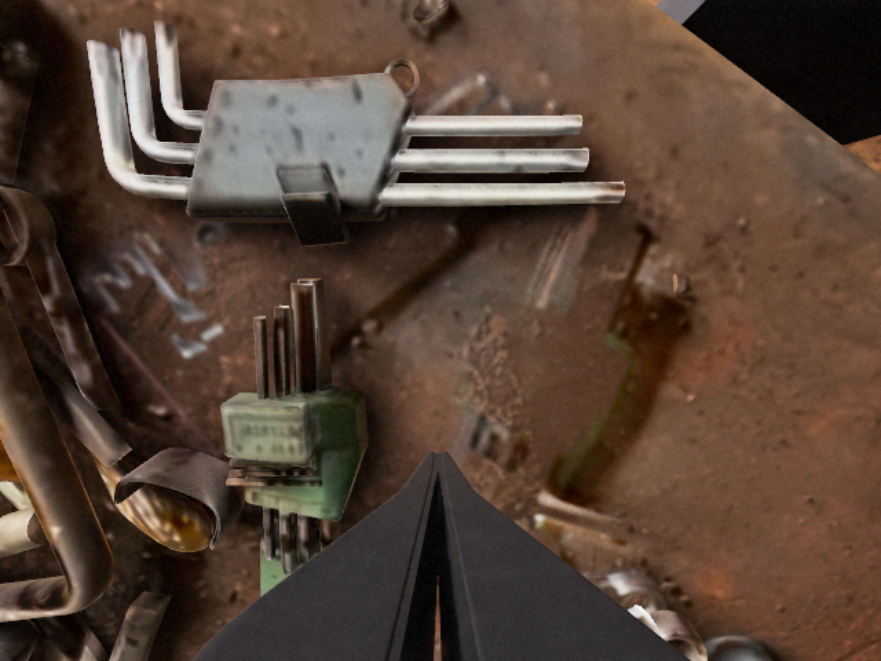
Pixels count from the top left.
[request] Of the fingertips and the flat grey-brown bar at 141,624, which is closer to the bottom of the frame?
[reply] the flat grey-brown bar at 141,624
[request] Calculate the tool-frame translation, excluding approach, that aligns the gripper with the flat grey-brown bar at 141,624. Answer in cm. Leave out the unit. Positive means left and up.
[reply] (12.5, -8.1)
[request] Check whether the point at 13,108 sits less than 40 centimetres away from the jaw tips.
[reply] yes
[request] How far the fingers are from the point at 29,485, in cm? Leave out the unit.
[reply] 14.5
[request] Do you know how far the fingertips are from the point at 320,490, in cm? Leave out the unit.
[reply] 5.4
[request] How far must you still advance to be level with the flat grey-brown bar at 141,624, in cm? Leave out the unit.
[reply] 5.4
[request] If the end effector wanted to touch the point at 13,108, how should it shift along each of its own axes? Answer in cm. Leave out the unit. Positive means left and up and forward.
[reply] (14.3, 11.6, 1.5)
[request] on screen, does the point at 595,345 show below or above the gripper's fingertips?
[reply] above
